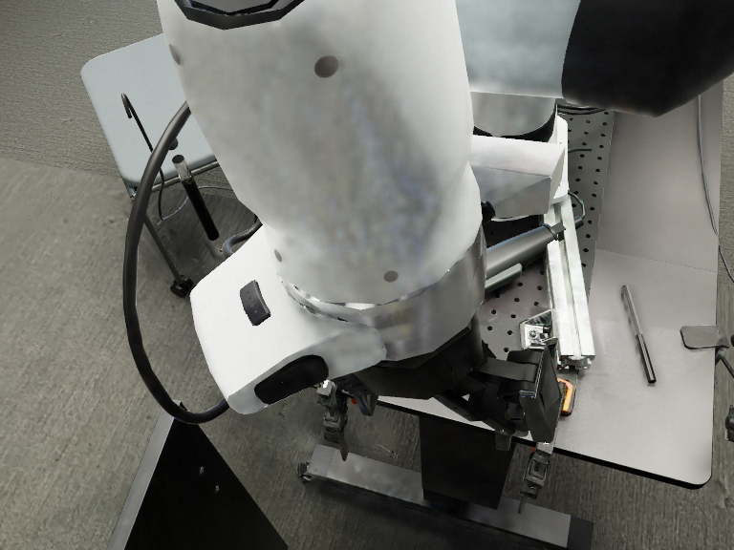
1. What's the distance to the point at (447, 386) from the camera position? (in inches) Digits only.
12.8
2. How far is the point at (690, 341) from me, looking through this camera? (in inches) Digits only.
32.3
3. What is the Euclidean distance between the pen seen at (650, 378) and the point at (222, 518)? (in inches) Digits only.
24.0
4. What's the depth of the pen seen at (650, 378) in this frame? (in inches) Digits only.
31.2
